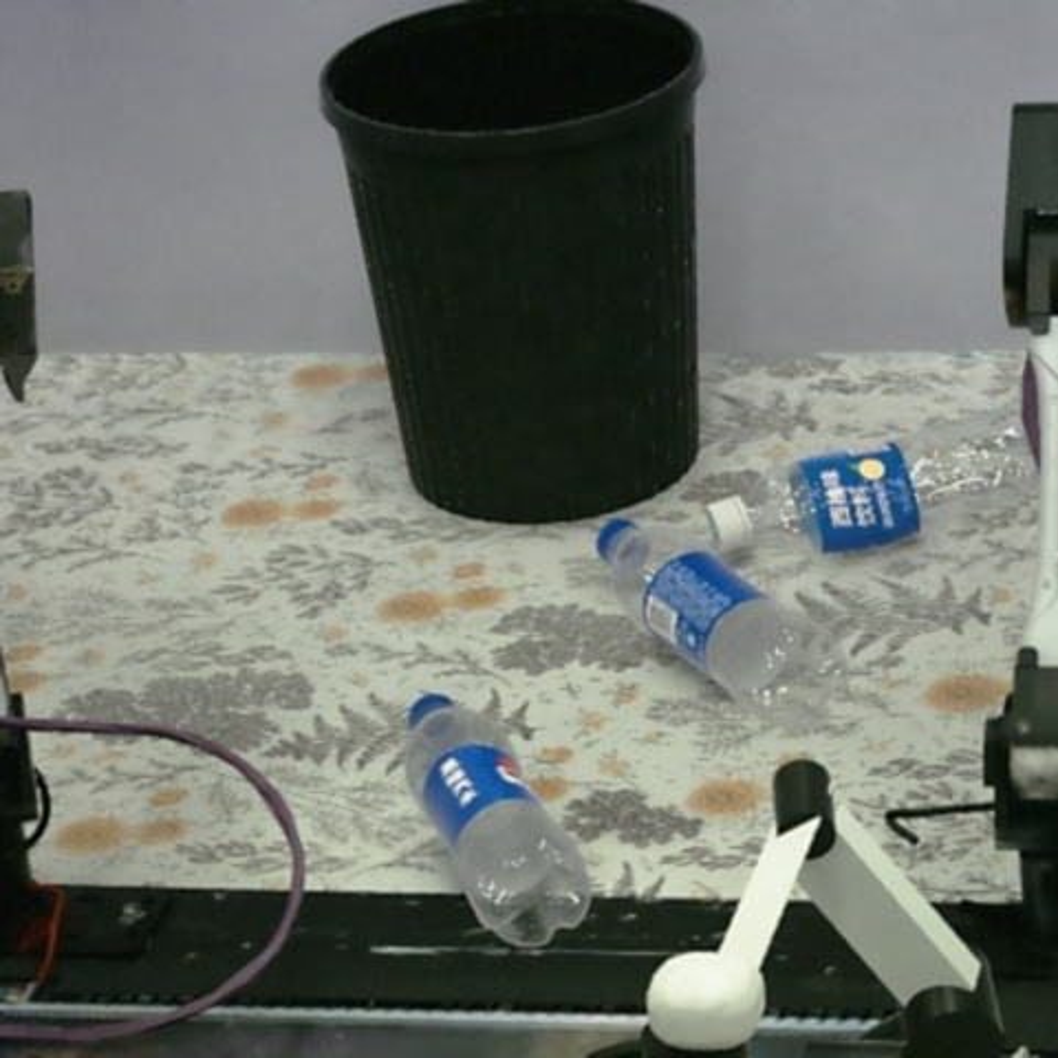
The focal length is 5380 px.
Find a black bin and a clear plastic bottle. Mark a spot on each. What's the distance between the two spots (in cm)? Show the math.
Black bin: at (591, 210), depth ≈ 325.8 cm
Clear plastic bottle: at (770, 684), depth ≈ 306.9 cm
Gap across the image ≈ 30.2 cm
Depth gap = 325.8 - 306.9 = 18.9 cm
Straight-line distance = sqrt(gap across the image^2 + depth gap^2) = sqrt(30.2^2 + 18.9^2) = 35.6 cm
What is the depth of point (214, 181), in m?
3.63
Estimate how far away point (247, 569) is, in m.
3.33
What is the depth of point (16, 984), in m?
2.90
